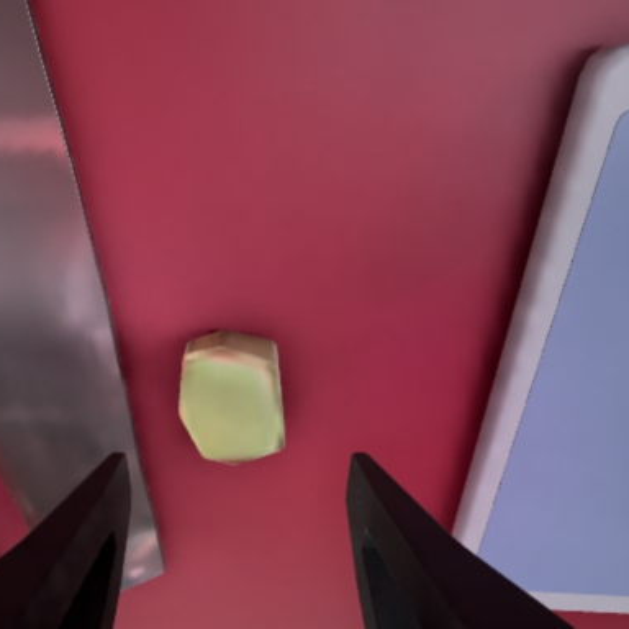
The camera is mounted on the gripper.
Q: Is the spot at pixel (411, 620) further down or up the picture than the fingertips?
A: In the picture, the spot at pixel (411, 620) appears further down.
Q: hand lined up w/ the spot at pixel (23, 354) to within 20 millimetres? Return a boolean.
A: false
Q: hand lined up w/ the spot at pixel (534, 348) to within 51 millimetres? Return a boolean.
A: false
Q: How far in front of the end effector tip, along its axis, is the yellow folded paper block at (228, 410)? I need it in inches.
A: Ignoring sideways offset, the yellow folded paper block at (228, 410) is ahead of the fingertips along the gripper's axis by 0.9 inches.
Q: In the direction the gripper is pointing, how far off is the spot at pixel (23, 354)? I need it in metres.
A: To be level with the spot at pixel (23, 354), the gripper must still advance 0.030 metres.
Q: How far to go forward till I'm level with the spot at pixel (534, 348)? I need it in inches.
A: To be level with the spot at pixel (534, 348), the gripper must still advance 1.0 inches.
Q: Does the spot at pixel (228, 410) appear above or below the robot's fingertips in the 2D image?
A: In the 2D image, the spot at pixel (228, 410) is above the robot's fingertips.
